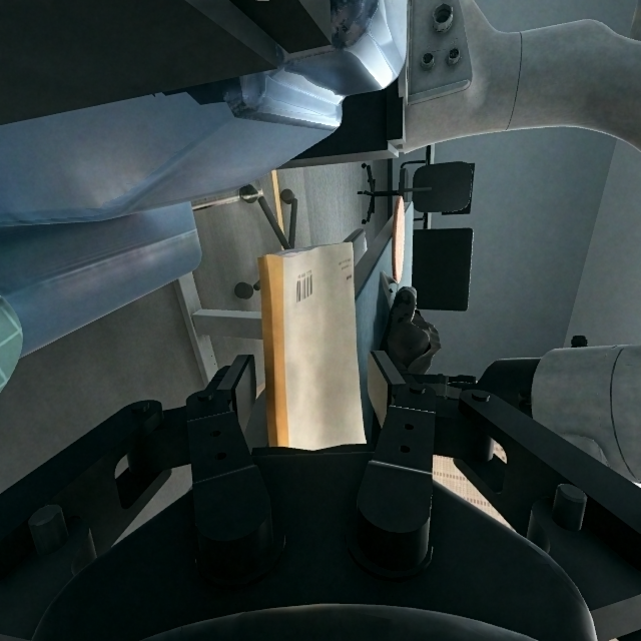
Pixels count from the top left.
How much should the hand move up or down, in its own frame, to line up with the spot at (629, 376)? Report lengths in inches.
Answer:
Move 0.7 in down.
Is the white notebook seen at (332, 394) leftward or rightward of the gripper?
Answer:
From what I can see, right.
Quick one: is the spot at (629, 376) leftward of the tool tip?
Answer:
nope
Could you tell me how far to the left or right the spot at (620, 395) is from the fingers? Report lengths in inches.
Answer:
My estimate is 7.1 in right.
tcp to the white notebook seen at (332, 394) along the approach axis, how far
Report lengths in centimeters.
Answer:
Looks like 6.6 cm.
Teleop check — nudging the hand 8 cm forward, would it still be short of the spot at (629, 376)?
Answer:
nope
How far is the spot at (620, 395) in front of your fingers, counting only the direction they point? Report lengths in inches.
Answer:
I'd say 1.2 in.
